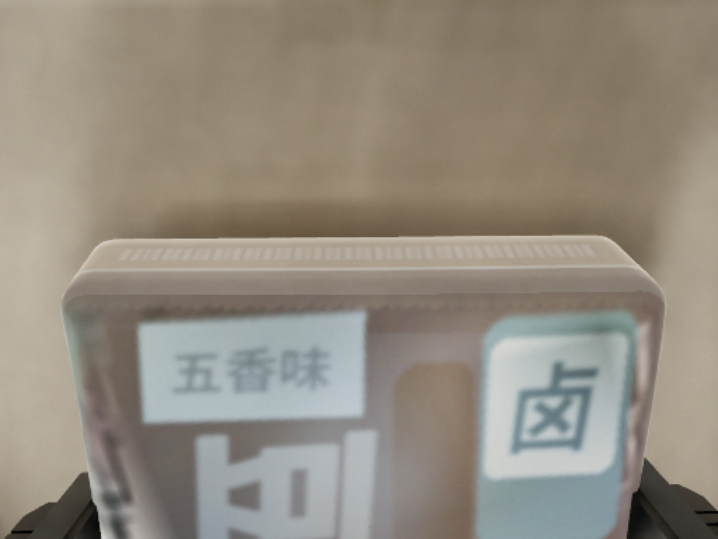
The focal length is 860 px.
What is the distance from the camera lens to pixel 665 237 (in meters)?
0.162

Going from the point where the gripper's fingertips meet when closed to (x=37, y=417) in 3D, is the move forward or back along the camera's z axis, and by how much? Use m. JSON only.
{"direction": "forward", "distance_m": 0.023}

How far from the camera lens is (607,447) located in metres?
0.123

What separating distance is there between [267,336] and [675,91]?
0.286 feet

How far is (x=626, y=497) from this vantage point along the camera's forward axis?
12.7 centimetres

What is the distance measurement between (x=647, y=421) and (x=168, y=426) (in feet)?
0.223

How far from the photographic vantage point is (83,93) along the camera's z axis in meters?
0.151

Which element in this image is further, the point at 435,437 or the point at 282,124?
the point at 282,124

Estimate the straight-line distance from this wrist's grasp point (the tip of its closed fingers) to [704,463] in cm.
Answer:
7.7

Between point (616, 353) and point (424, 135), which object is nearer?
point (616, 353)

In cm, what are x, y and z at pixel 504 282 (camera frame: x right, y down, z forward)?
(2.0, 0.2, 11.8)

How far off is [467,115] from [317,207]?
0.032 meters

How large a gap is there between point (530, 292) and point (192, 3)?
3.00 inches

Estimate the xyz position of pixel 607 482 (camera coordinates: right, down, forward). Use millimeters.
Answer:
(36, 31, 125)

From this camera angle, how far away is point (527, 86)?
15.2cm

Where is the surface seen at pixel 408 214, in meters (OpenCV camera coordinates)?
(0.009, -0.010, 0.160)

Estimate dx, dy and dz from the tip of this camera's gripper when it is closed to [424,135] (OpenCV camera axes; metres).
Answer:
(0.011, -0.066, 0.004)

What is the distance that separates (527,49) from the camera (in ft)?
0.492

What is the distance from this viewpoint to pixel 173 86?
15.1 cm

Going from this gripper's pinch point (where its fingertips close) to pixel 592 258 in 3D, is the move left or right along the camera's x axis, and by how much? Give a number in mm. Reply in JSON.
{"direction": "right", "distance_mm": 33}

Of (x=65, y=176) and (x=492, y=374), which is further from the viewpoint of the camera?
(x=65, y=176)

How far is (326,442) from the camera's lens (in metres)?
0.122

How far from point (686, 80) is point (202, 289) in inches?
3.68

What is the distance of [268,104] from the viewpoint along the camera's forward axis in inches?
6.00

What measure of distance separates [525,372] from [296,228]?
5.8 cm
